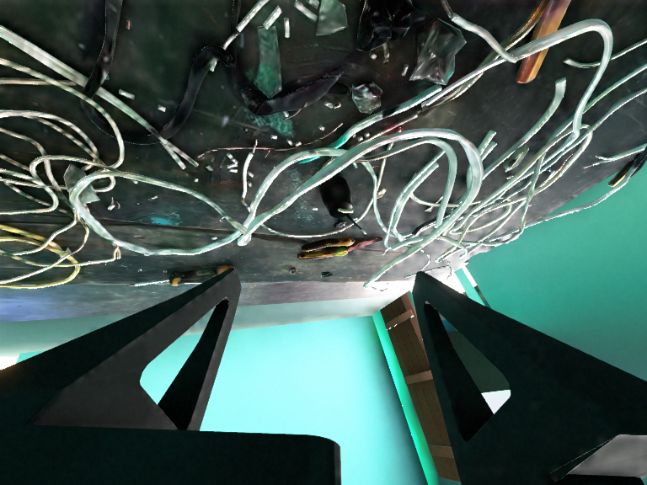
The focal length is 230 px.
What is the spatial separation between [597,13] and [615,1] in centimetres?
1.3

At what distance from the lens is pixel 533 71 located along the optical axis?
9.06 inches

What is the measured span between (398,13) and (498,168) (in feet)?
0.99

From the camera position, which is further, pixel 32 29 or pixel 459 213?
pixel 459 213

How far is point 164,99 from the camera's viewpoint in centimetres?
19.8

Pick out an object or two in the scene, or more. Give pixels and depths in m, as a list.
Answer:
- white cable (350, 157): 0.139 m
- crumpled clear film (432, 62): 0.216 m
- black cylindrical component (336, 202): 0.287 m

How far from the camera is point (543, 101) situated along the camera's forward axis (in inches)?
11.08

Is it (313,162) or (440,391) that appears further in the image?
(313,162)

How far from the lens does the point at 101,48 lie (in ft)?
0.54

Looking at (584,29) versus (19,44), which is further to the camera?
(584,29)

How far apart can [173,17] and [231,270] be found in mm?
187

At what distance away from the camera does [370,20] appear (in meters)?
0.17

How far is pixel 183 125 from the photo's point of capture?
0.22 m

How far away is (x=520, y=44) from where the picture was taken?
22.2 centimetres

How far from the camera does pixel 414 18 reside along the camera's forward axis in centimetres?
18.9

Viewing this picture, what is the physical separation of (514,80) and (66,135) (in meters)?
0.44

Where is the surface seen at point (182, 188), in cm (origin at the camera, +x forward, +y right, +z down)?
(23.8, -14.6, -5.6)

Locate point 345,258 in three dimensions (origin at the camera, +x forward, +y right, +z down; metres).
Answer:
(0.508, 0.049, 0.036)
